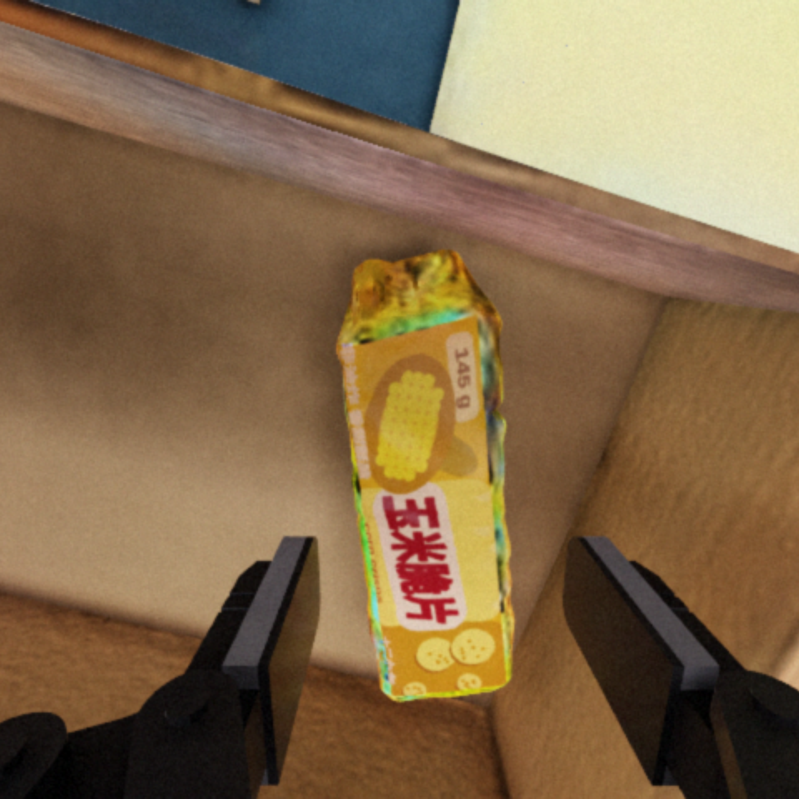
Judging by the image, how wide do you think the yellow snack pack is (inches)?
2.3
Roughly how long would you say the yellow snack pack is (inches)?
7.3
